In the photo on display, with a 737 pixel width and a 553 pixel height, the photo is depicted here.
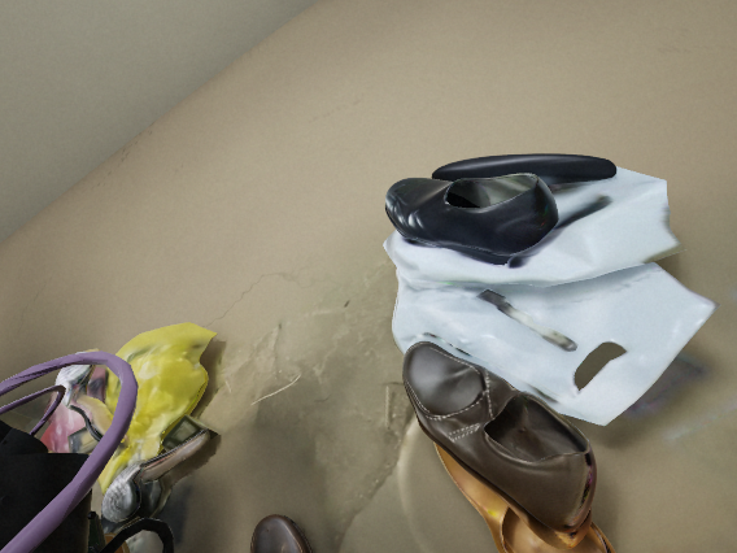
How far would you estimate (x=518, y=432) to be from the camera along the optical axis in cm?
50.1

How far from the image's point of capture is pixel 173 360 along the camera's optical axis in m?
0.767

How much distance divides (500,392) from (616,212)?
0.789 ft

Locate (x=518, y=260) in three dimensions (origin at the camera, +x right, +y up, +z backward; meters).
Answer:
(0.168, 0.018, -0.520)

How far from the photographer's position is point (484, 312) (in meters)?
0.603

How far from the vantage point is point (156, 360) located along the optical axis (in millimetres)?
754

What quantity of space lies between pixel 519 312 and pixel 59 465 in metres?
0.509

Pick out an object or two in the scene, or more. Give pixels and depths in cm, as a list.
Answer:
- black shoe (466, 203): 63.3 cm
- white plastic bag (565, 277): 52.0 cm
- dark brown shoe (550, 496): 41.1 cm

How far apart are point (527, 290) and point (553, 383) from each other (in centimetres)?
13.1

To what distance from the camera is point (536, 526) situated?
448 millimetres

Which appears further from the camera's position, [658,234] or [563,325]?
[563,325]

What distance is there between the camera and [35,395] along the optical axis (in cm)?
38.5

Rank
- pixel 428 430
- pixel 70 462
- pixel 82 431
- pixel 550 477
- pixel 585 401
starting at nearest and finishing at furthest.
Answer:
pixel 70 462 < pixel 550 477 < pixel 585 401 < pixel 428 430 < pixel 82 431

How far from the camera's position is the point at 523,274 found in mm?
530

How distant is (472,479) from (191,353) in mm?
508

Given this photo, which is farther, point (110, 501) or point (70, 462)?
point (110, 501)

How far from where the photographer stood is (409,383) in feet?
1.922

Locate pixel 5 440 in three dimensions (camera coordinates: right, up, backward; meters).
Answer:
(-0.313, -0.142, -0.395)
